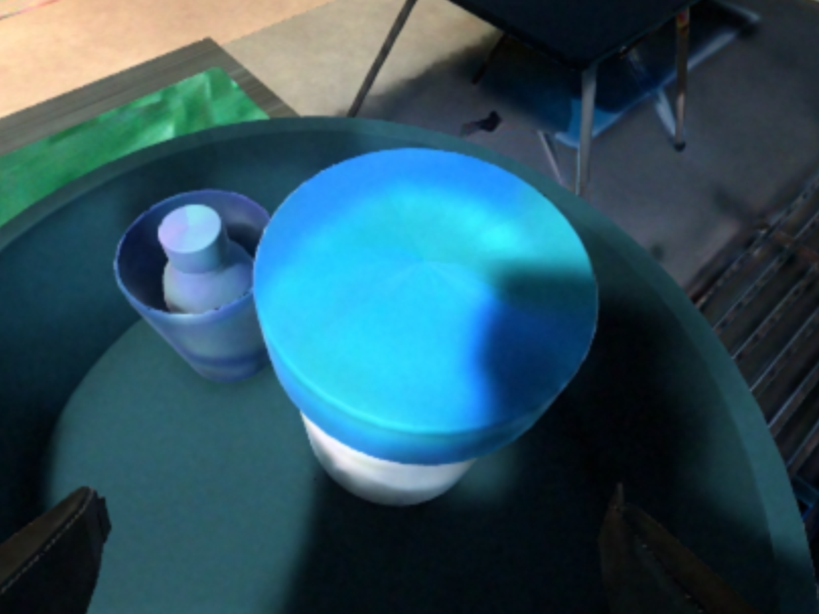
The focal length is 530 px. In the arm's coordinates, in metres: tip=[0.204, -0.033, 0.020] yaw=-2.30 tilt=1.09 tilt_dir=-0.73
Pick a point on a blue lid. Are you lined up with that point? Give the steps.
Blue lid: pixel (404, 351)
Going straight down, the gripper lands at: (354, 579)
Gap right in the picture ≈ 0.009 m
Gap up in the picture ≈ 0.035 m
Picture right, in the arm's axes = (cos(yaw), sin(yaw)) = (cos(-2.30), sin(-2.30)) = (-0.666, -0.746)
Picture up, in the arm's axes = (-sin(yaw), cos(yaw)) = (0.746, -0.666)
Move = gap right * picture right + gap up * picture up = 0.009 * (-0.666, -0.746) + 0.035 * (0.746, -0.666) = (0.020, -0.030) m
Goal = tip + move = (0.204, -0.033) + (0.020, -0.030) = (0.224, -0.063) m
Length of the move = sqrt(0.020^2 + (-0.030)^2) = 0.036 m
Lined up (within 0.02 m)? 0.036 >= 0.02, so no
